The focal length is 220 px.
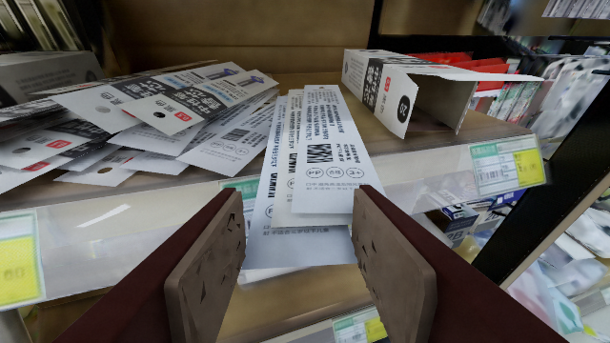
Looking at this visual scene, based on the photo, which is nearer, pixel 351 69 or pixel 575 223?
pixel 351 69

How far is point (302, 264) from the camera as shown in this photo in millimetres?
65

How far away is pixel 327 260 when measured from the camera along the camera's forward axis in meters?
0.066

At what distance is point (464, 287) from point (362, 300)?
1.016ft

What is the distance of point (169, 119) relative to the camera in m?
0.137

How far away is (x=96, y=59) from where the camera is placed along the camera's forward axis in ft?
0.756

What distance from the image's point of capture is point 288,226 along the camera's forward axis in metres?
0.073

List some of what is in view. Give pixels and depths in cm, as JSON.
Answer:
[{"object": "refill packet", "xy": [22, 110], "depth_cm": 11.8}]

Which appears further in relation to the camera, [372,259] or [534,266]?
[534,266]

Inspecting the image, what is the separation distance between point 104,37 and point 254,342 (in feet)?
1.319

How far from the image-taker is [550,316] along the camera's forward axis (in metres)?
0.493

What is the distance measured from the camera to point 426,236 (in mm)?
40

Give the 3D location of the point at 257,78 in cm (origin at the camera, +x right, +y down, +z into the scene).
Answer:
(-5.6, -11.1, 25.8)

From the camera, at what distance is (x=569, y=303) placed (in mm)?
559

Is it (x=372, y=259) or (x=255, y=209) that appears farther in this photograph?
(x=255, y=209)

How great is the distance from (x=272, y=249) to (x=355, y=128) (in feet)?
0.301

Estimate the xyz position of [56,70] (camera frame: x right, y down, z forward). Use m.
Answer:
(-0.210, -0.086, 0.183)

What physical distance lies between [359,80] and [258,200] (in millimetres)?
209
